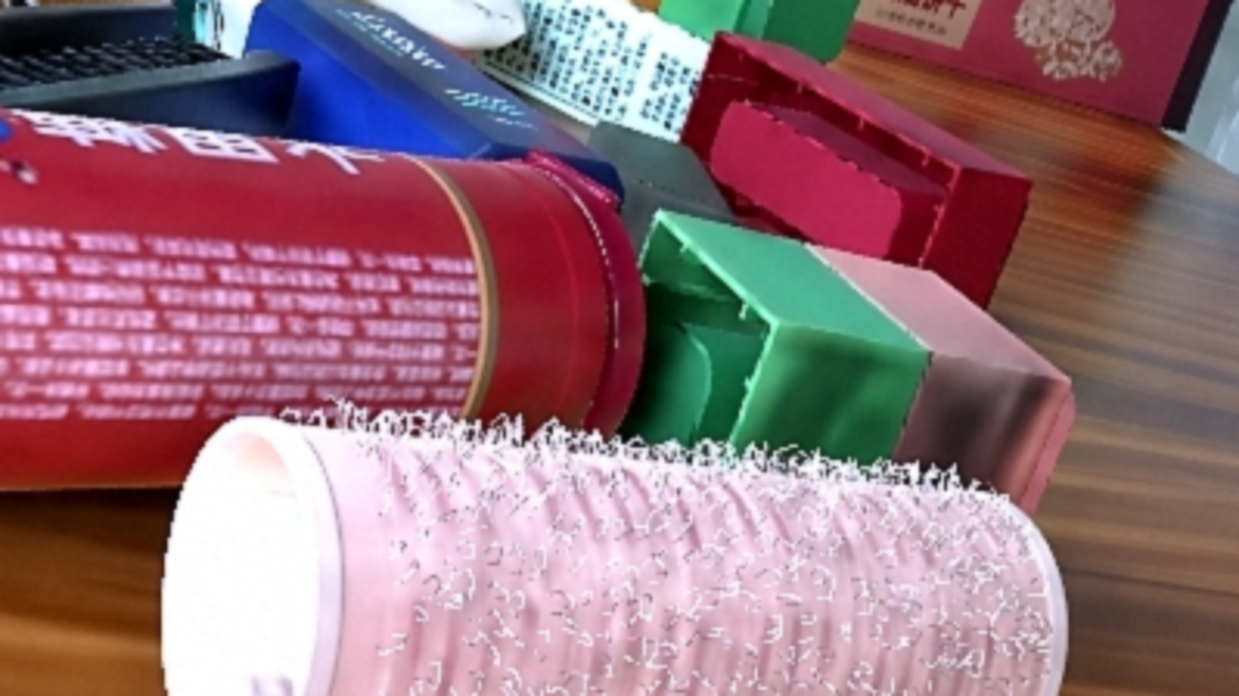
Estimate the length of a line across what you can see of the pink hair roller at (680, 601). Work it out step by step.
True size: about 7.5 cm
Edge pixels: (161, 609), (1064, 596)
Size in the image = sqrt((1064 - 161)^2 + (609 - 596)^2) = 903 px
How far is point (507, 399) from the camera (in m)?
0.200
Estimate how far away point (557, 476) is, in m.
0.151
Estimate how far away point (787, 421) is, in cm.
20.6
